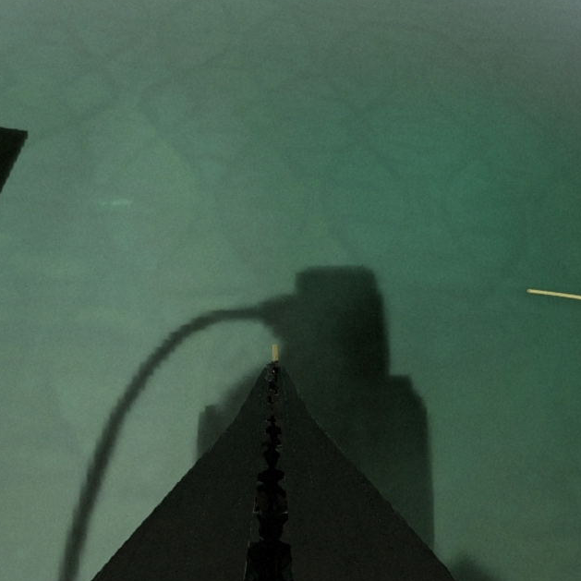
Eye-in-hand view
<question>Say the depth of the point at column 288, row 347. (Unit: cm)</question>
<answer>roughly 14.1 centimeters</answer>
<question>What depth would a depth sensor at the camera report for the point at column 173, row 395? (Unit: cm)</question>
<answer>roughly 12.9 centimeters</answer>
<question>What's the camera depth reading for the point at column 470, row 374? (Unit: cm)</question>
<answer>roughly 14.6 centimeters</answer>
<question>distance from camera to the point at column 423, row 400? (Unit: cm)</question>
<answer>roughly 14.0 centimeters</answer>
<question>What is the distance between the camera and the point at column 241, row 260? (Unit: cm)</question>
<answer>roughly 15.4 centimeters</answer>
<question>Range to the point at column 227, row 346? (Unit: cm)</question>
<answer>roughly 13.9 centimeters</answer>
